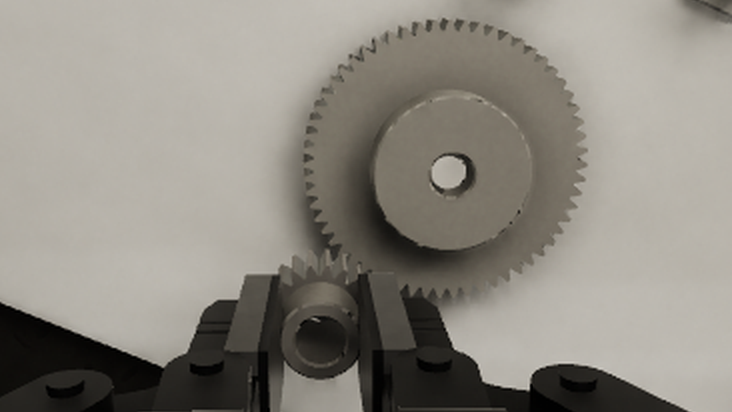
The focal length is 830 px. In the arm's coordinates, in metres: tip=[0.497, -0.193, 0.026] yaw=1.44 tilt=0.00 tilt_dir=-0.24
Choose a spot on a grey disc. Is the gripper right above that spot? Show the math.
Grey disc: at (365, 155)
Spot straight below the gripper: (319, 255)
Error right in the image ≈ 0.010 m
Error up in the image ≈ 0.026 m
Image right, in the arm's axes = (cos(yaw), sin(yaw)) = (cos(1.44), sin(1.44)) = (0.130, 0.991)
Image up, in the arm's axes = (-sin(yaw), cos(yaw)) = (-0.991, 0.130)
Move = error right × image right + error up × image up = 0.010 × (0.130, 0.991) + 0.026 × (-0.991, 0.130) = (-0.024, 0.013) m
Target = tip + move = (0.497, -0.193) + (-0.024, 0.013) = (0.473, -0.180) m
Length of the move = √((-0.024)² + 0.013²) = 0.027 m
Lined up (within 0.02 m)? 0.027 ≥ 0.02, so no
